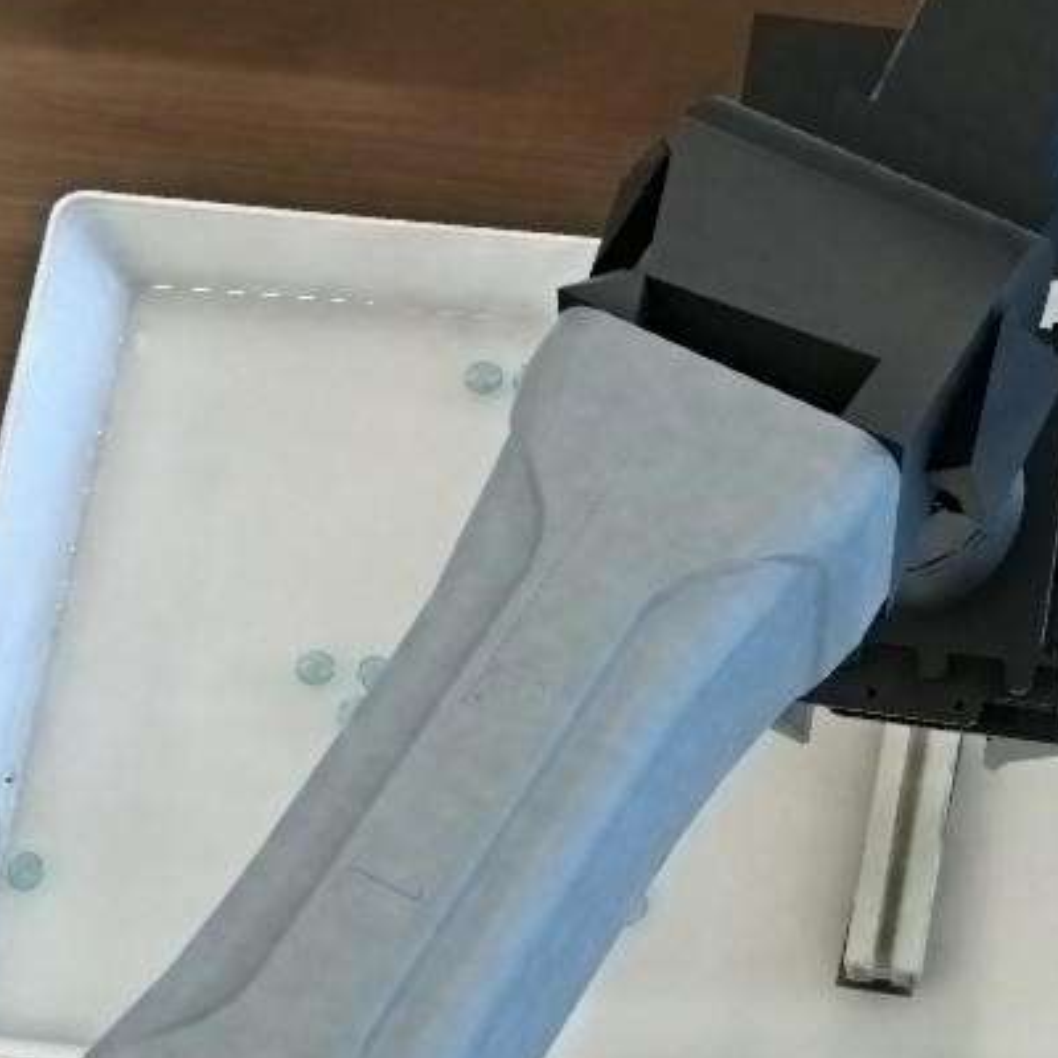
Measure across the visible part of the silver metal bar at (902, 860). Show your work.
Actual size ≈ 2.1 cm
Edge pixels: (862, 853), (938, 867)
Size in the image = √((938 - 862)² + (867 - 853)²) = 77 px
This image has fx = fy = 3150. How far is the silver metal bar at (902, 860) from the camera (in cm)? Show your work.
Depth = focal length × actual size / size in the image = 3150 × 2.1 / 77 = 85.9 cm
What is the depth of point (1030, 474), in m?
0.716
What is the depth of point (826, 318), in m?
0.536
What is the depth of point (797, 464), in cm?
51.7
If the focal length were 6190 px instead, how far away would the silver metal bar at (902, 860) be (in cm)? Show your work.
Depth = focal length × actual size / size in the image = 6190 × 2.1 / 77 = 168.8 cm
